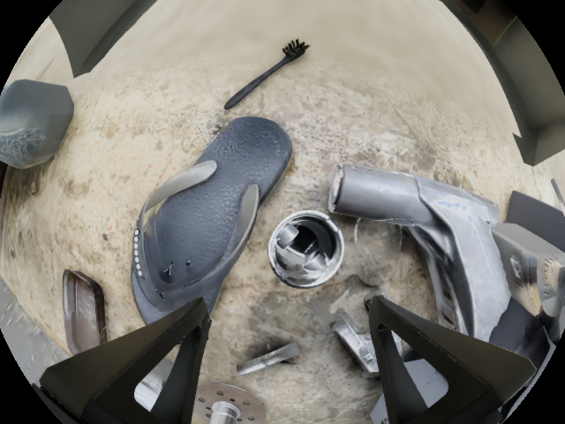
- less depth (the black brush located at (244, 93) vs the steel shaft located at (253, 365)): the steel shaft
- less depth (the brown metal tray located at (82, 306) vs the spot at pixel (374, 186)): the spot at pixel (374, 186)
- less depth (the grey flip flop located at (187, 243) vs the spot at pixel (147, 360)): the spot at pixel (147, 360)
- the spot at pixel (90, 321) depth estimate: 19.1 cm
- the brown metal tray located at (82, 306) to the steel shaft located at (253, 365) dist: 27.4 cm
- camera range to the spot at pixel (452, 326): 14.9 cm
